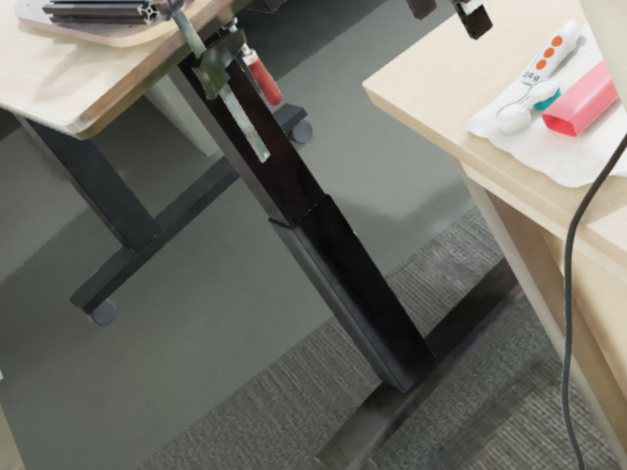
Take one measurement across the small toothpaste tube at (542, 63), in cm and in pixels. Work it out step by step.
Physical size ≈ 6.2 cm
Opposite edges: (525, 84), (569, 34)
Size in the image = √((569 - 525)² + (84 - 34)²) = 67 px
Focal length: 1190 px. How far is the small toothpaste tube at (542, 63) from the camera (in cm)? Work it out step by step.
Depth = focal length × physical size / size in the image = 1190 × 6.2 / 67 = 110.1 cm
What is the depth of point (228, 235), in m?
2.741
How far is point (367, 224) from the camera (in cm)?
252.8
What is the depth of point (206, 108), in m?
1.587
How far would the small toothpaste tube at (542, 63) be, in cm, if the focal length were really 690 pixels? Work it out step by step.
Depth = focal length × physical size / size in the image = 690 × 6.2 / 67 = 63.9 cm
